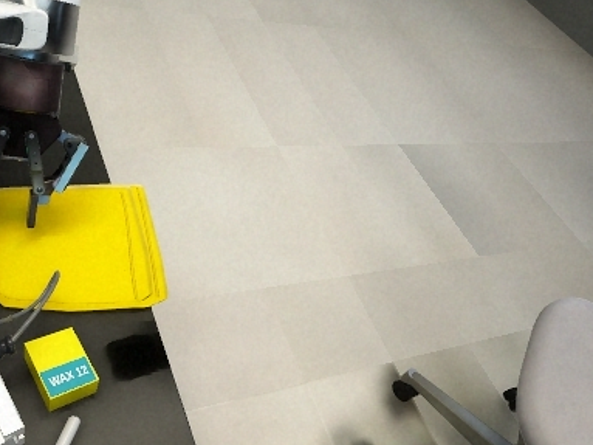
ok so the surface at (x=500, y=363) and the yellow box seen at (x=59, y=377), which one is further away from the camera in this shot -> the surface at (x=500, y=363)
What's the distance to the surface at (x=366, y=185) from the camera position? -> ~6.9 ft
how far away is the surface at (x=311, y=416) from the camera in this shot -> ~4.5 ft
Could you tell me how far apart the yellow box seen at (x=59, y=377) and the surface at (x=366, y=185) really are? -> ~5.7 ft
